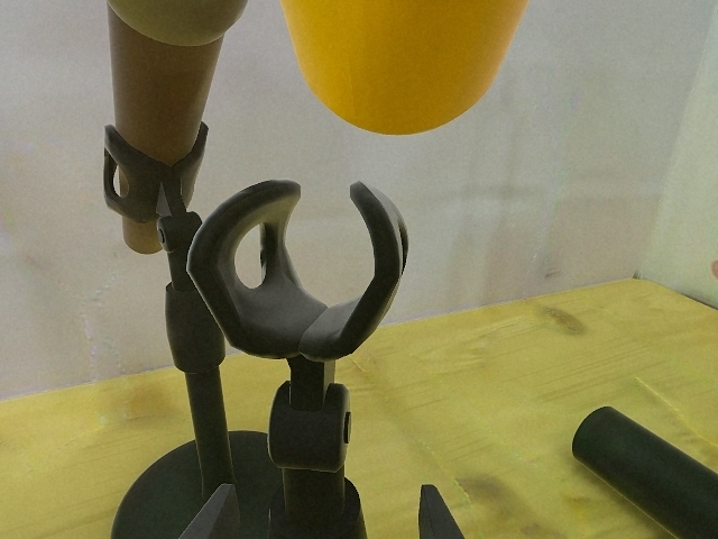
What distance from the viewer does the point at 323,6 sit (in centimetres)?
3.9

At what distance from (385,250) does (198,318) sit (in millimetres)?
154

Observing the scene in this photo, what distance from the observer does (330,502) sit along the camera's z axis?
9.8 cm

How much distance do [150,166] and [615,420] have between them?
11.01 inches

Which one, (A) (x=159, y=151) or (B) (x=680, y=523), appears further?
(B) (x=680, y=523)

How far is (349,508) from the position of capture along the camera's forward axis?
0.104 m

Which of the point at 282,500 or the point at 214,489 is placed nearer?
the point at 282,500

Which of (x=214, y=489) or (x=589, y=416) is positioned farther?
(x=589, y=416)

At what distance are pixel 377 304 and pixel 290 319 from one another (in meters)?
0.026

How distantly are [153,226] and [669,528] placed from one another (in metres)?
0.299

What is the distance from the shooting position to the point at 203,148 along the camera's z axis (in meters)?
0.199

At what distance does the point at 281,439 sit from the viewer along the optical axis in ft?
0.292

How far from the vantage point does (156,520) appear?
0.799 ft

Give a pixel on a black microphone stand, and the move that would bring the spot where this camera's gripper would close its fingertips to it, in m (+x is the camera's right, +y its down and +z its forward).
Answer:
(298, 437), offset (-0.003, -0.027, -0.032)

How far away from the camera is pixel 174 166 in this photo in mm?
192

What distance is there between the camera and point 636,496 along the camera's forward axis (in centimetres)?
26.1

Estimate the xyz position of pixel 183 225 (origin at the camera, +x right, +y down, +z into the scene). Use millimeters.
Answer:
(-70, -18, 196)

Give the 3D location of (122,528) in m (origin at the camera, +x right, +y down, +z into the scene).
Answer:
(-0.116, 0.128, 0.241)
